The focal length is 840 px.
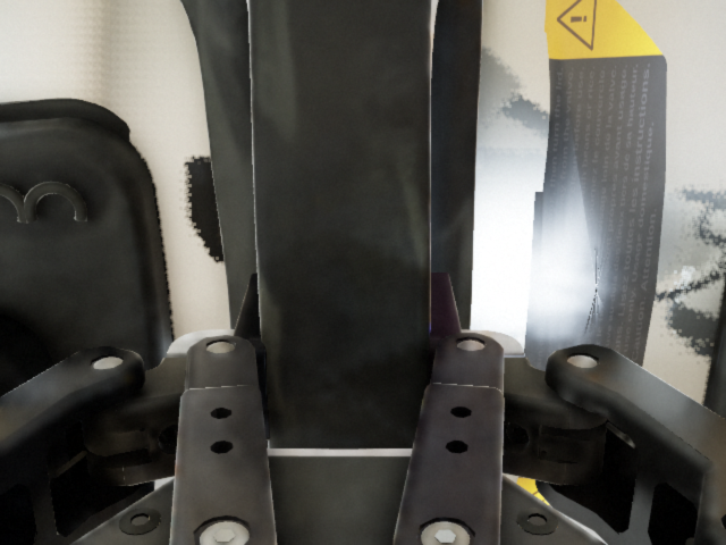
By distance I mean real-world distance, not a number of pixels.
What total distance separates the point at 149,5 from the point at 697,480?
0.146 m

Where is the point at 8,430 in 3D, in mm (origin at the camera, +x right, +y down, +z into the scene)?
(-52, 23, 123)

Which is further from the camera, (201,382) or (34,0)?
(34,0)

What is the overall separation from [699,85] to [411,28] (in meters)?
0.082

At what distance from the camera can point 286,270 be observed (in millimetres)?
152

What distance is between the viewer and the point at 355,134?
0.148m

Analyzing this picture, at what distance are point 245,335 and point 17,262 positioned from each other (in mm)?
68

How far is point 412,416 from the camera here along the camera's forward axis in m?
0.161

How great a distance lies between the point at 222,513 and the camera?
98 mm

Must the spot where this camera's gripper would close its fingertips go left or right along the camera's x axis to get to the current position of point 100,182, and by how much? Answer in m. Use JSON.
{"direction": "left", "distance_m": 0.056}

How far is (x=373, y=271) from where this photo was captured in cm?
15.2

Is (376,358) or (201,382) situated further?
(376,358)

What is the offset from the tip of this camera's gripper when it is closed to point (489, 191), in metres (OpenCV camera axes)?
(0.033, -0.028, 0.003)

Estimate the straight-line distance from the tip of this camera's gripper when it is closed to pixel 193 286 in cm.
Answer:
4.1

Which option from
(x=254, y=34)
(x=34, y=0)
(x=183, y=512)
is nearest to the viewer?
(x=183, y=512)

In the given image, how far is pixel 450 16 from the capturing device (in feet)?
0.584

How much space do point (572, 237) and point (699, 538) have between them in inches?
4.16

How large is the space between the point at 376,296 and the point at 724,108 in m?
0.100

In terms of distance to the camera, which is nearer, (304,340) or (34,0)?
(304,340)

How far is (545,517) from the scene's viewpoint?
107mm

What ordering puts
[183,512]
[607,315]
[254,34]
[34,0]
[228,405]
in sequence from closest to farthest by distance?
[183,512]
[228,405]
[254,34]
[34,0]
[607,315]

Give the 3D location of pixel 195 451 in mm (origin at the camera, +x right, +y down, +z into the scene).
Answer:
(-22, 23, 111)

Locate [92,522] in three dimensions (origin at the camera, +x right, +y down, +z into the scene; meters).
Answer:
(-0.045, 0.042, 0.141)

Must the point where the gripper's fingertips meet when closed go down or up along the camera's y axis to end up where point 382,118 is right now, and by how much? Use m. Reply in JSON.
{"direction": "up", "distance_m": 0.036}

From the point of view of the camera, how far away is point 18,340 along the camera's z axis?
19.5 centimetres

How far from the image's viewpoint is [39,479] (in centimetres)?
12.8

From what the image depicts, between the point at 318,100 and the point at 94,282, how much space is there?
80 mm
